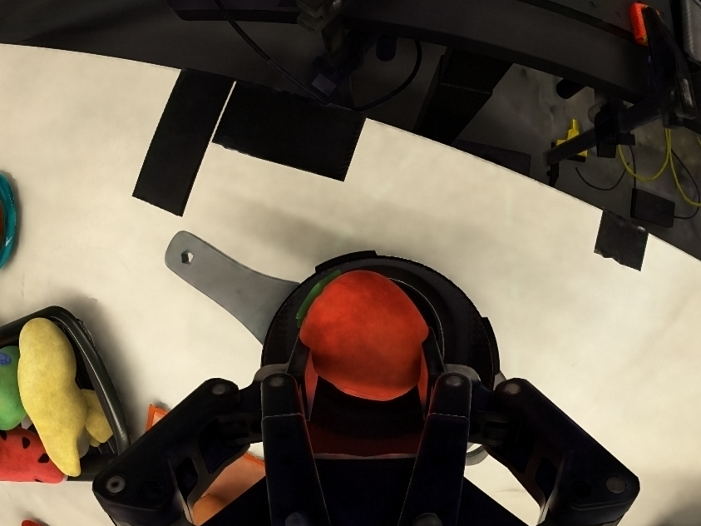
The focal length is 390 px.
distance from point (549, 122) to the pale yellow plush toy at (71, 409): 122.2 cm.
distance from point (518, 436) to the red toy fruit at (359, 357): 6.4 cm.
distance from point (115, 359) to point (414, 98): 98.8 cm.
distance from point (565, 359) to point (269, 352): 21.2 cm.
